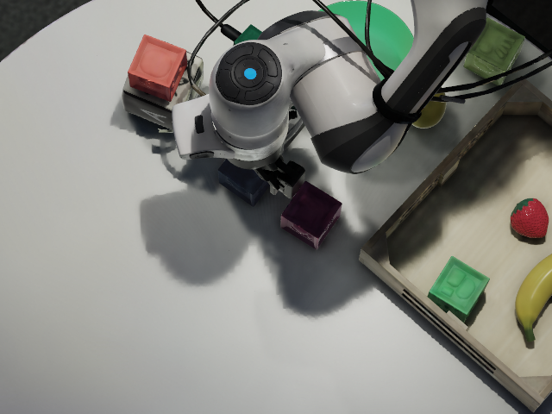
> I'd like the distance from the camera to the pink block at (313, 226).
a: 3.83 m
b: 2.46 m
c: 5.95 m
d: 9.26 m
b: 2.46 m
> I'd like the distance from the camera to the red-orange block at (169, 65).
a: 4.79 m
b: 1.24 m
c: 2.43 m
c: 2.43 m
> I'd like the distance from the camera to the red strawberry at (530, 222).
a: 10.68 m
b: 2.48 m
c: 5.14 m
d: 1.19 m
b: 2.48 m
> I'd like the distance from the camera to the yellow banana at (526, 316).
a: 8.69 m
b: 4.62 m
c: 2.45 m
c: 2.45 m
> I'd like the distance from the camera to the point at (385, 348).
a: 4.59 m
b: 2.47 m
b: 2.47 m
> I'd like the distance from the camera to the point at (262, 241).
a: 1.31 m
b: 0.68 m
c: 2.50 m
c: 2.50 m
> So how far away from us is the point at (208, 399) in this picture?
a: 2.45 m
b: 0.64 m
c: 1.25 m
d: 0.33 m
a: 2.45 m
